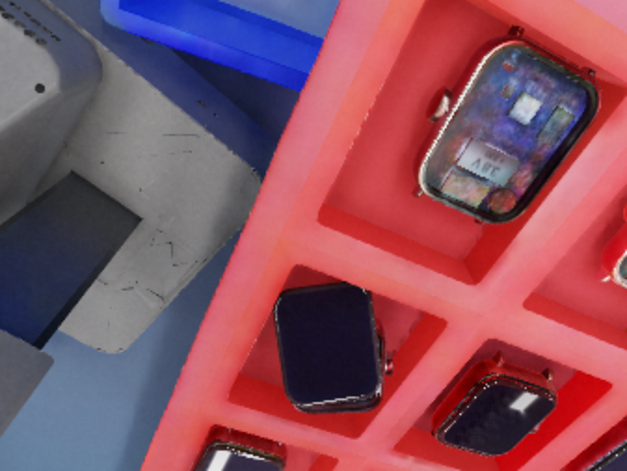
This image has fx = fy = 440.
- is pixel (77, 153) closer than 40 cm to the camera
- no
- is the smartwatch component near (320, 350) closer than 7 cm to the camera
- no
- is pixel (538, 51) closer than 20 cm to the camera
- yes
- is pixel (341, 228) closer than 9 cm to the camera
- no
- is pixel (235, 179) closer than 30 cm to the camera
- no
- is pixel (521, 363) closer than 7.4 cm to the camera
- no
- distance camera pixel (54, 49)
Round it.
- 52 cm
